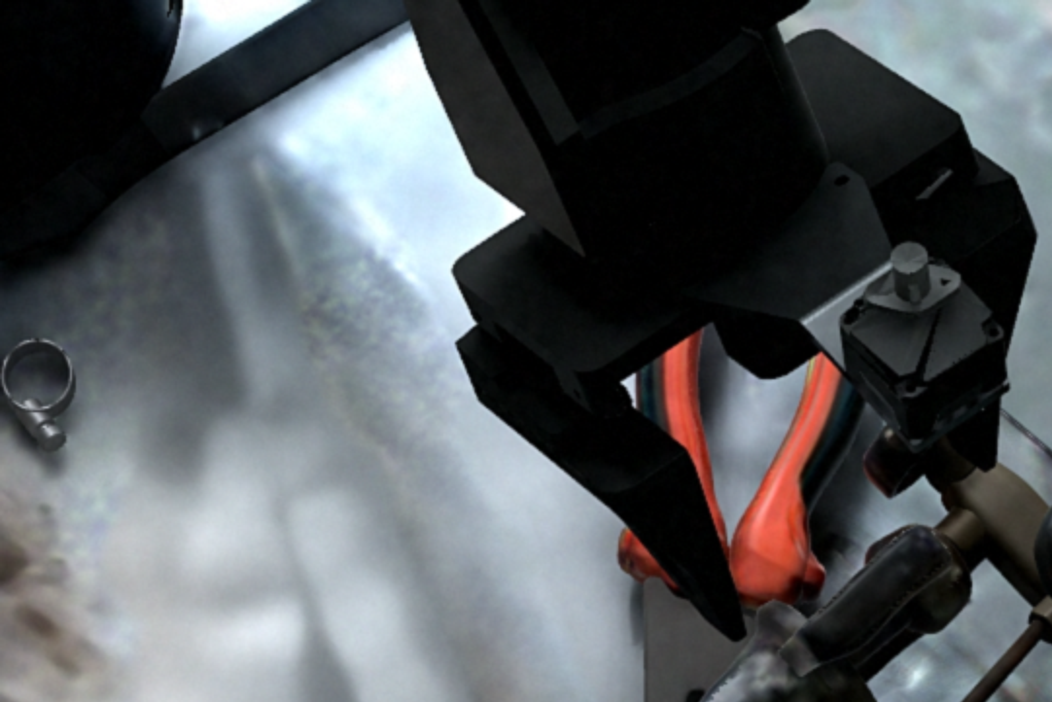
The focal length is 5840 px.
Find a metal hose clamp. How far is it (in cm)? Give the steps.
Pixel: (30, 417)
Opposite edges: (15, 412), (73, 371)
Apparent size = √((73 - 15)² + (412 - 371)²) = 71 px
Real size ≈ 1.8 cm
Depth = focal length × real size / apparent size = 5840 × 1.8 / 71 = 148.1 cm
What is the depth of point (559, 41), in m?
1.19
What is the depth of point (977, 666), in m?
1.44
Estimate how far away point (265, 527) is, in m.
1.46
